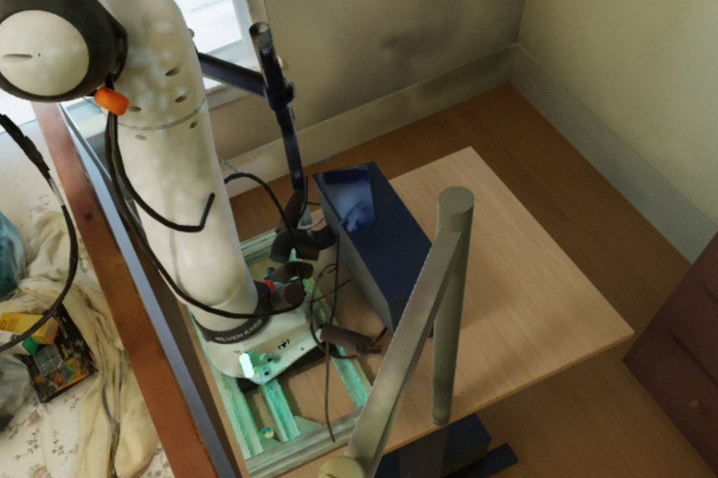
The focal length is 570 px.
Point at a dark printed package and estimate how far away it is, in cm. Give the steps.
Pixel: (46, 367)
Opposite edges: (27, 366), (81, 339)
Apparent size = √((81 − 27)² + (366 − 339)²) = 60 px
Real size ≈ 12.1 cm
Distance from the camera = focal length × real size ÷ apparent size = 570 × 12.1 ÷ 60 = 115.0 cm
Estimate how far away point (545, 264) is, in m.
1.119
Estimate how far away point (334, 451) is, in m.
0.985
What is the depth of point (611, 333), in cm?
102.8
